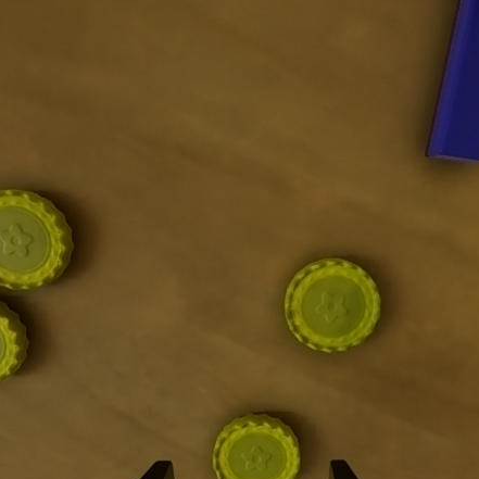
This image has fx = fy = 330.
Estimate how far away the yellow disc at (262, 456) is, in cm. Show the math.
True size ≈ 3.1 cm
Edge pixels: (213, 456), (299, 456)
Size in the image = 299 − 213 = 86 px
Depth = focal length × true size / size in the image = 330 × 3.1 / 86 = 11.9 cm
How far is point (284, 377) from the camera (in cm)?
12.2
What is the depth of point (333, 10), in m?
0.099
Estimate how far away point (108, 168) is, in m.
0.107
